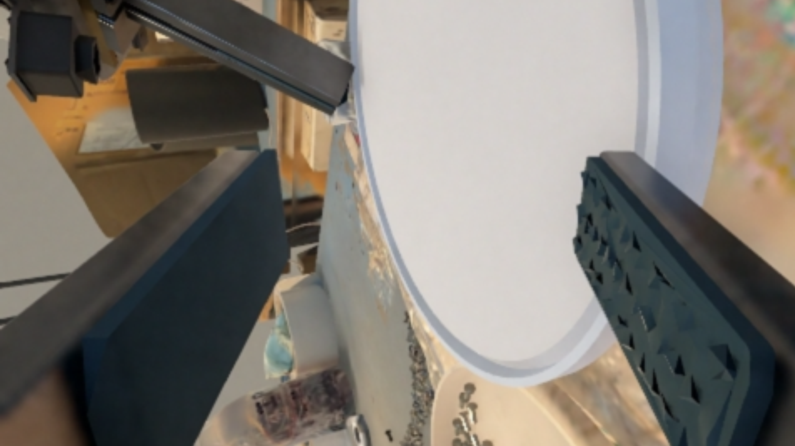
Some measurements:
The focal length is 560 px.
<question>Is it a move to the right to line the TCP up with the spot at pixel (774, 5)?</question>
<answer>Yes.</answer>
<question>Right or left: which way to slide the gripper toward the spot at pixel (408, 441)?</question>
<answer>Left.</answer>
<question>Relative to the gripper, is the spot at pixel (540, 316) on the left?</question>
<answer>No.</answer>
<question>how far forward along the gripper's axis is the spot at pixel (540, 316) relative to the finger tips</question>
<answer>About 3.0 cm.</answer>
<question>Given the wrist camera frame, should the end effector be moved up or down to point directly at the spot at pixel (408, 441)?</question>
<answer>Down.</answer>
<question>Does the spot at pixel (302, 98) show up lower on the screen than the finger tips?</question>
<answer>No.</answer>
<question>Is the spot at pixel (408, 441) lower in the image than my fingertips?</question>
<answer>Yes.</answer>
